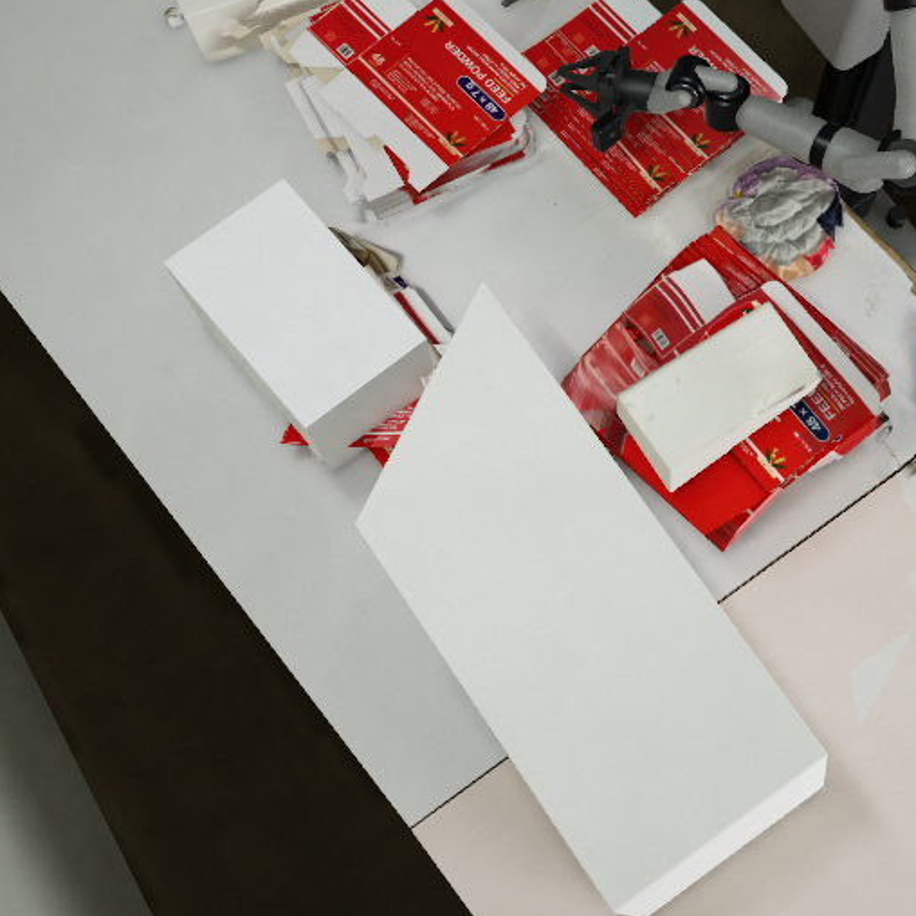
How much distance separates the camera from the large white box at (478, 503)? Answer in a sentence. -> The estimated depth of the large white box at (478, 503) from the camera is 170 centimeters.
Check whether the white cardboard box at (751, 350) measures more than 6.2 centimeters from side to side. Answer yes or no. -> yes
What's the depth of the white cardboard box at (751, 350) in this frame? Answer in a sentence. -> The camera sees the white cardboard box at (751, 350) at a depth of 189 centimeters.
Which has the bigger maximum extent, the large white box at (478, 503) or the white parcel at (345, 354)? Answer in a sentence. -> In reality, between the large white box at (478, 503) and the white parcel at (345, 354), the bigger object is the large white box.
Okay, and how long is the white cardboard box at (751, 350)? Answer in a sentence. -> The longest measurement of the white cardboard box at (751, 350) is around 25 centimeters.
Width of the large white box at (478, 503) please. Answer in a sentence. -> The physical width of the large white box at (478, 503) comes out to 30 centimeters.
